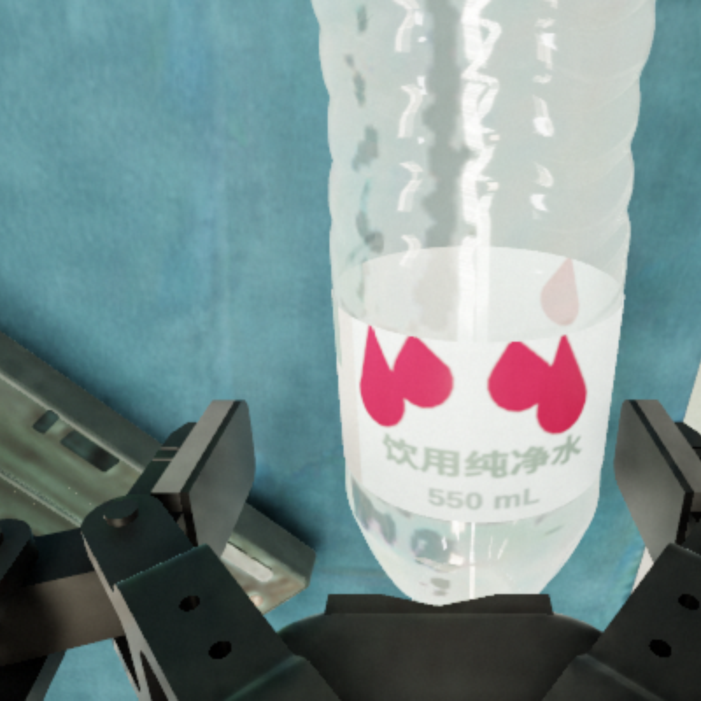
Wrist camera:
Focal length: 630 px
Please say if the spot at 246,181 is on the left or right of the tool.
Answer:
left
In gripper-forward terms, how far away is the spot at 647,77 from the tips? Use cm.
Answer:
3.6
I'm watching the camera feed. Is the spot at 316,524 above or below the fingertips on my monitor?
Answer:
below
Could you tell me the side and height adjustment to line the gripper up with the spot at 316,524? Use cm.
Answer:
4.0 left, then 6.4 down
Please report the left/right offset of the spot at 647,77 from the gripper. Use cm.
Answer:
5.2 right
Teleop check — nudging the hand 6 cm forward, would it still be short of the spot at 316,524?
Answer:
no
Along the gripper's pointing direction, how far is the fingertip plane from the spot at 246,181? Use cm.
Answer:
3.8
